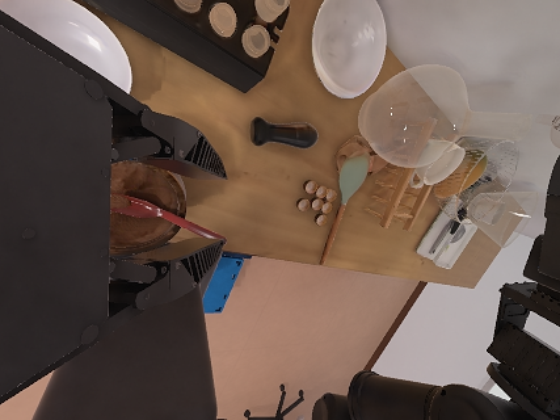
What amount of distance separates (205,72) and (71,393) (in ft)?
1.380

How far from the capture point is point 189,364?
323 millimetres

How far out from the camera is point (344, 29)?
1.245ft

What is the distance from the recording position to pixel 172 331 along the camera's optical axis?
360 millimetres

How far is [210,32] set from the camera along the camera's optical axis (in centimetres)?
26.5

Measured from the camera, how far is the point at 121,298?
0.104m

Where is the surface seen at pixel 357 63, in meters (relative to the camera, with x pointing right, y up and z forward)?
(0.150, 0.275, 0.402)

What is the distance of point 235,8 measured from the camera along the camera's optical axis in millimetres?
264

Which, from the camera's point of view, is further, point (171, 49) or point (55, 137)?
point (171, 49)

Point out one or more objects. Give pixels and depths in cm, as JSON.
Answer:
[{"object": "red spoon", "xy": [150, 209], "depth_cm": 31.9}, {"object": "mint spatula", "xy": [349, 168], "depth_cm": 50.5}, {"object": "clear round glass container", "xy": [440, 116], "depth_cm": 31.9}, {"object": "white bowl", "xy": [335, 58], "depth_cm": 40.0}]

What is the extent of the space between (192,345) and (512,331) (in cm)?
41.0

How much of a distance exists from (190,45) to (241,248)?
356 millimetres

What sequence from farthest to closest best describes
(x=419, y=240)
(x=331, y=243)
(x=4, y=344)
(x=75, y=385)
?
(x=419, y=240), (x=331, y=243), (x=75, y=385), (x=4, y=344)

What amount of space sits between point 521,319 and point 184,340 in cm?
44.1

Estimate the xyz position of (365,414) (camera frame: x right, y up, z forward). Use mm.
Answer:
(131, -306, 319)

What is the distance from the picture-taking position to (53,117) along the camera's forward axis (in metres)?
0.061

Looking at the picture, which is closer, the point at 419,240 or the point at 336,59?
the point at 336,59

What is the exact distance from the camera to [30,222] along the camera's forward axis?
58mm
